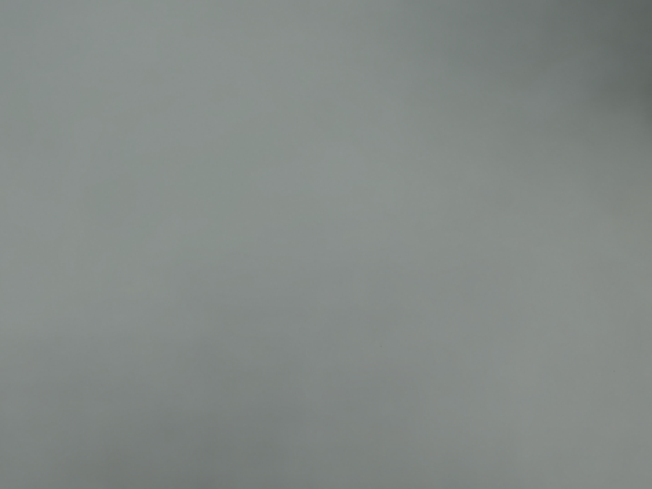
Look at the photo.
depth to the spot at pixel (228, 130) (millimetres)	233
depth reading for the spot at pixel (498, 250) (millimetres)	219
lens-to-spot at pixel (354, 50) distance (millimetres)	245
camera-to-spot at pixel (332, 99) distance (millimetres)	238
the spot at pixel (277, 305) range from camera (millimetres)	212
